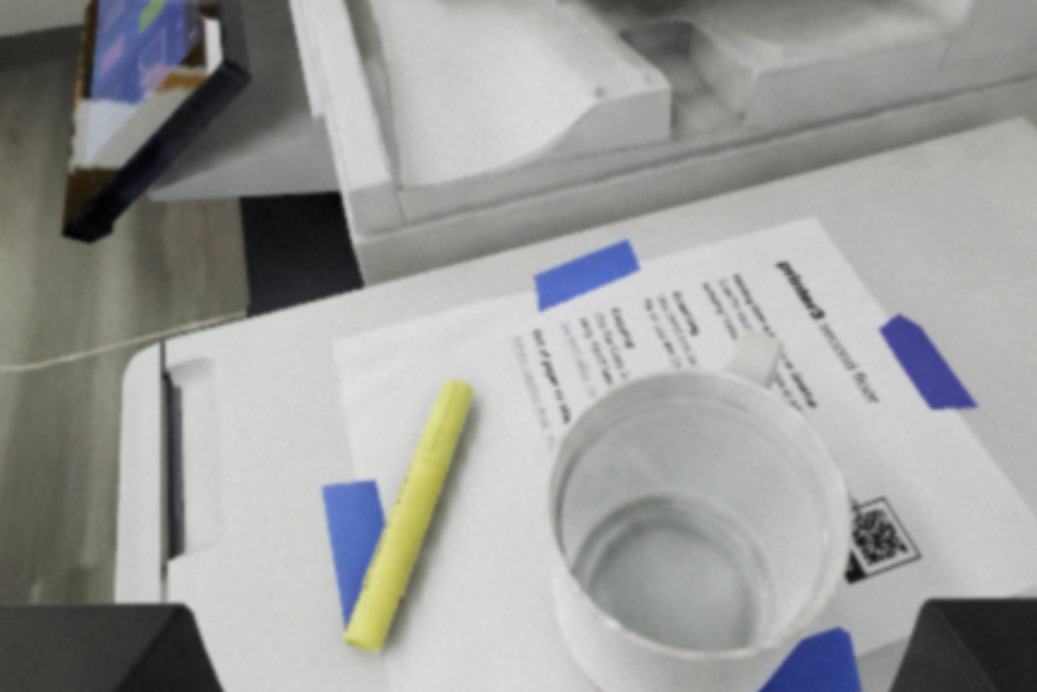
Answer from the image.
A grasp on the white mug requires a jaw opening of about 9 cm.
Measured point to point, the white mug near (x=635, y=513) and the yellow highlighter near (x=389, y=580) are 10 cm apart.
